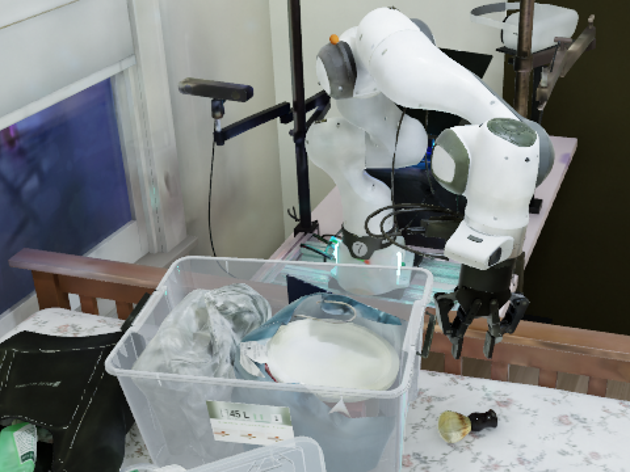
For the spot at 597,232 and the spot at 282,344, how much farther from the camera is the first? Round it.

The spot at 597,232 is 1.3 meters farther back.

For the spot at 122,55 and the shaving brush near 456,432, how much farther from the camera is the first? Round it.

The spot at 122,55 is 0.8 meters farther back.

For the spot at 449,34 and the spot at 33,374, how much farther from the camera is the first? Round it.

The spot at 449,34 is 1.2 meters farther back.

Checking: how far is the spot at 1,361 from my camera right now? Round it.

Close to 1.9 meters.

what is distance of the spot at 116,275 to the camera
Round it.

The camera is 2.1 meters from the spot at 116,275.

